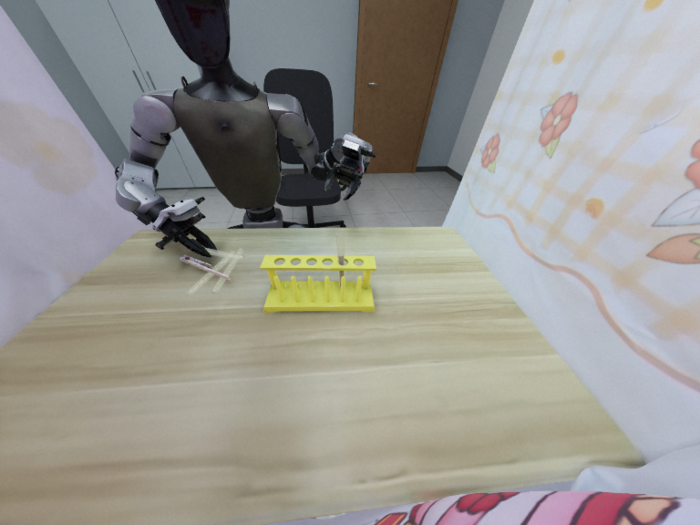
(1) Is the yellow test tube rack located at (x=331, y=298) farther from the camera than the surface at (x=313, y=453), or is it the other way around?
(A) the yellow test tube rack located at (x=331, y=298)
(B) the surface at (x=313, y=453)
Solution: A
(2) What is the depth value of the surface at (x=198, y=488)?
(A) 25 cm
(B) 13 cm
Solution: A
(3) Between the surface at (x=374, y=323) and the surface at (x=258, y=214), which is nearer the lens?
(A) the surface at (x=374, y=323)
(B) the surface at (x=258, y=214)
Solution: A
(4) how far between the yellow test tube rack located at (x=331, y=298) and the surface at (x=241, y=447)
(A) 14 cm
(B) 26 cm
Solution: B
(5) At what distance from the camera does the surface at (x=115, y=447) appear?
(A) 27 cm
(B) 55 cm
Solution: A
(6) Please tell me whether the surface at (x=241, y=447) or the surface at (x=119, y=170) is farther from the camera.
(A) the surface at (x=119, y=170)
(B) the surface at (x=241, y=447)
Solution: A
(7) What is the true 3D distance from the surface at (x=374, y=323) to the surface at (x=198, y=488)?
(A) 20 cm
(B) 33 cm
Solution: B
